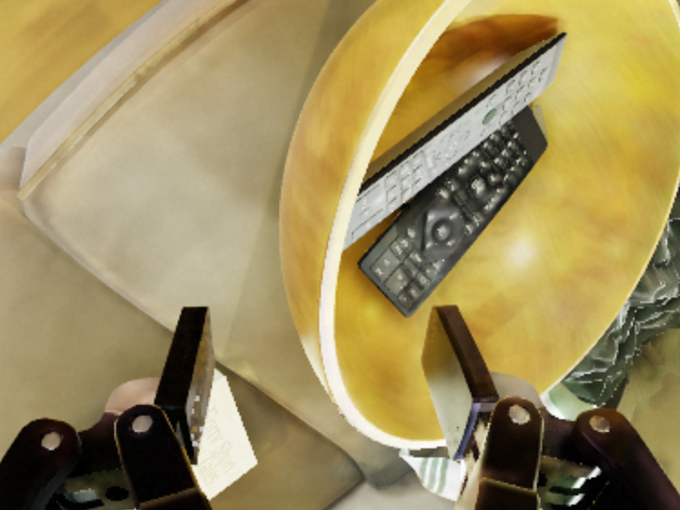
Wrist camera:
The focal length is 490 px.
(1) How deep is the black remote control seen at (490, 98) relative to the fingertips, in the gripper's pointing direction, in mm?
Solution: 138 mm
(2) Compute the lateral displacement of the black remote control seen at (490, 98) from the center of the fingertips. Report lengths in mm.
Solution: Right 100 mm
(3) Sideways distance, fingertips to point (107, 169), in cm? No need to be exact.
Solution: Left 11 cm
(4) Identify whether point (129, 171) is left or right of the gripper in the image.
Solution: Left
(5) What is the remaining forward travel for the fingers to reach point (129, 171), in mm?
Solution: 143 mm
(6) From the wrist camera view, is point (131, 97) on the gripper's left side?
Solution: Yes
